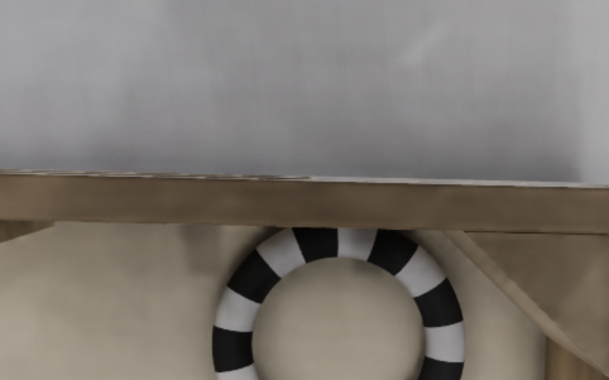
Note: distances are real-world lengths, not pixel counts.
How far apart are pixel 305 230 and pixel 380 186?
0.047 metres

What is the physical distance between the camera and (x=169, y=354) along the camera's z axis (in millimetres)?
250

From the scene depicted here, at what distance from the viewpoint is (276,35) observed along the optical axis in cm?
25.1

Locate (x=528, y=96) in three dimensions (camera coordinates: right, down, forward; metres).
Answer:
(0.055, -0.023, 0.253)

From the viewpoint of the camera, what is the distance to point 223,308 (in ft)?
0.792

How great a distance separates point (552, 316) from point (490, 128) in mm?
66

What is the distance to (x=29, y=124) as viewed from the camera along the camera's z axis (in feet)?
0.820

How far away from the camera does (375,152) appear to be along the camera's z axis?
252mm

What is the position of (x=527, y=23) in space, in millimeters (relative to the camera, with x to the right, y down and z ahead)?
(55, -41, 252)

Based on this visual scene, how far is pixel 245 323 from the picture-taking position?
9.49 inches

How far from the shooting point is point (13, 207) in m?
0.197

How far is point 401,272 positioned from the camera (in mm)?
242

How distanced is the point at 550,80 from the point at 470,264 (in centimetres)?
5.0

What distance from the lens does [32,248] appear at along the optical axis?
0.248 meters

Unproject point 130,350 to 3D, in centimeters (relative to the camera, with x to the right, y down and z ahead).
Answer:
(-4.2, 3.9, 25.0)
